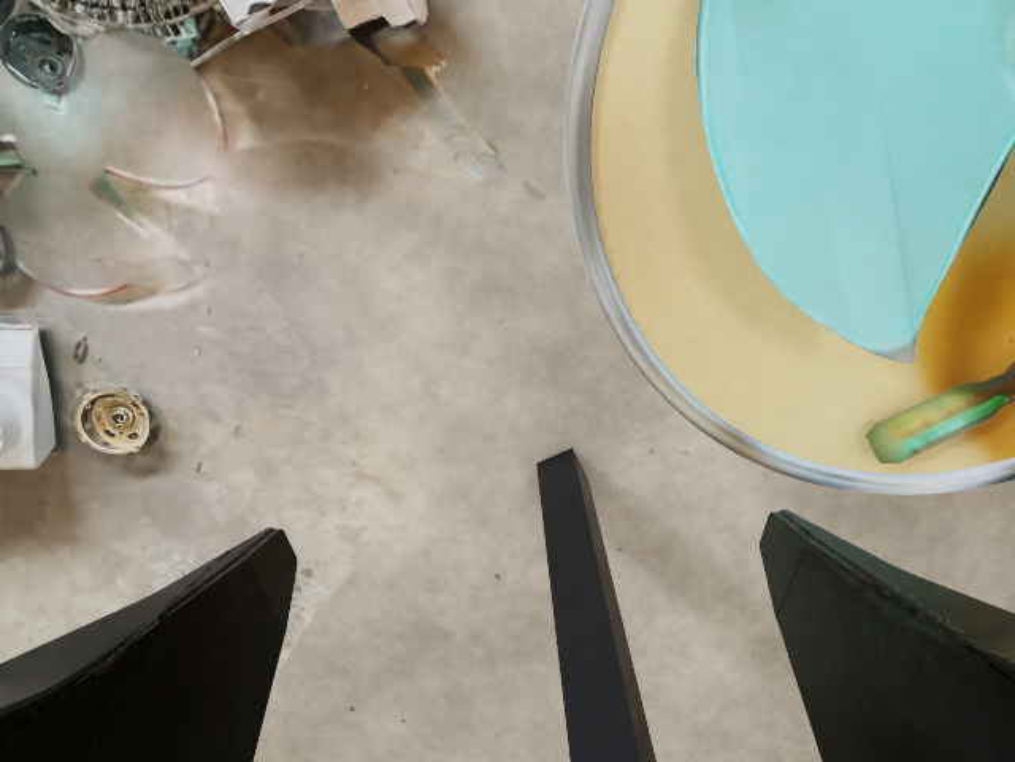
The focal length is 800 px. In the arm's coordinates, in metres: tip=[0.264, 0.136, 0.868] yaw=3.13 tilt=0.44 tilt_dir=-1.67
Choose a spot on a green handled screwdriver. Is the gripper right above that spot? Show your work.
Green handled screwdriver: at (977, 404)
Spot straight below the gripper: (497, 149)
Error right in the picture ≈ 0.235 m
Error up in the picture ≈ -0.092 m
Picture right, in the arm's axes = (cos(yaw), sin(yaw)) = (cos(3.13), sin(3.13)) = (-1.000, 0.012)
Picture up, in the arm's axes = (-sin(yaw), cos(yaw)) = (-0.012, -1.000)
Move = error right * picture right + error up * picture up = 0.235 * (-1.000, 0.012) + (-0.092) * (-0.012, -1.000) = (-0.234, 0.095) m
Goal = tip + move = (0.264, 0.136) + (-0.234, 0.095) = (0.030, 0.231) m
Distance to move = sqrt((-0.234)^2 + 0.095^2) = 0.253 m
Lined up (within 0.02 m)? 0.253 >= 0.02, so no
